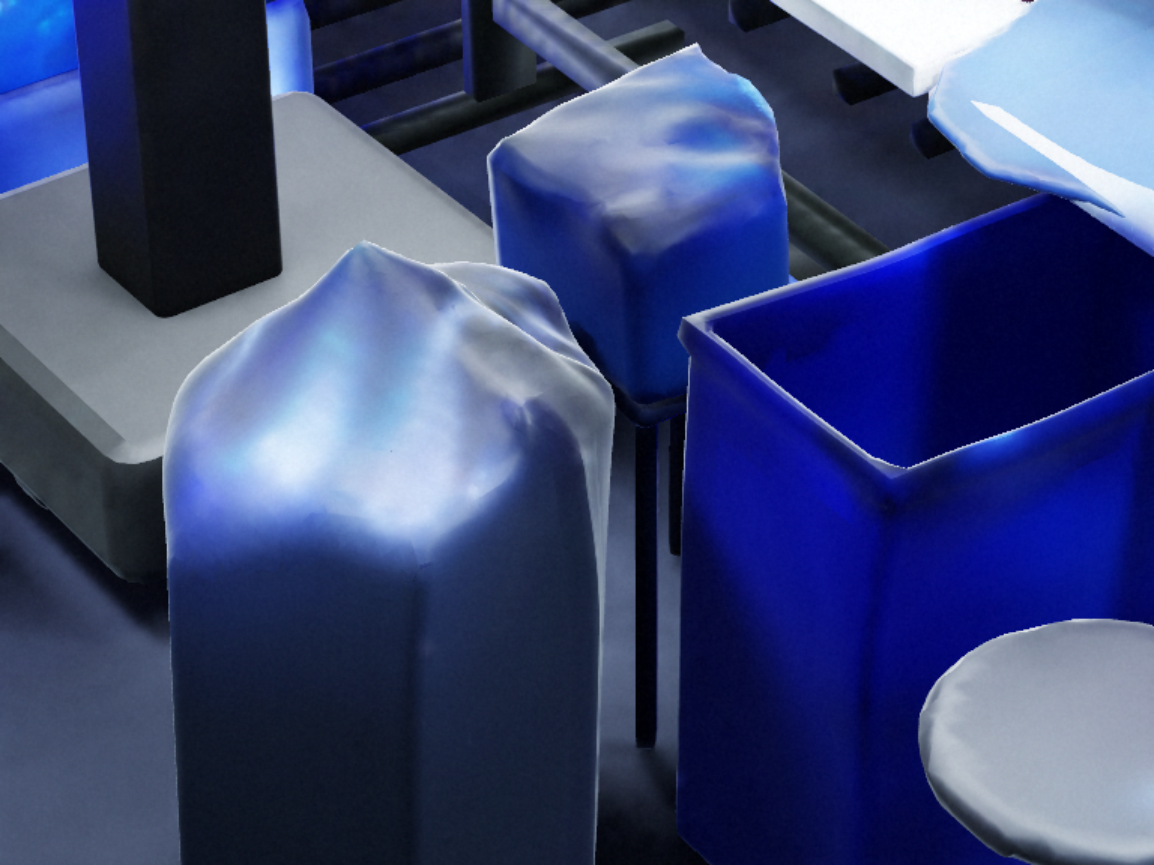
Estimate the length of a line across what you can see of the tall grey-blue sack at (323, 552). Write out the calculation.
True size ≈ 39.5 cm
Opposite edges: (167, 552), (606, 552)
Apparent size = 606 - 167 = 439 px
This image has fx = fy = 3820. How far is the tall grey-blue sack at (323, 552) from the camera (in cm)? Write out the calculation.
Depth = focal length * true size / apparent size = 3820 * 39.5 / 439 = 343.7 cm
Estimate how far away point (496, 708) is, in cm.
342.5
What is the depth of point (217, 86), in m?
4.082
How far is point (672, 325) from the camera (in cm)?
365.7
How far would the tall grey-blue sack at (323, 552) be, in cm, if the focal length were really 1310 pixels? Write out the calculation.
Depth = focal length * true size / apparent size = 1310 * 39.5 / 439 = 117.9 cm
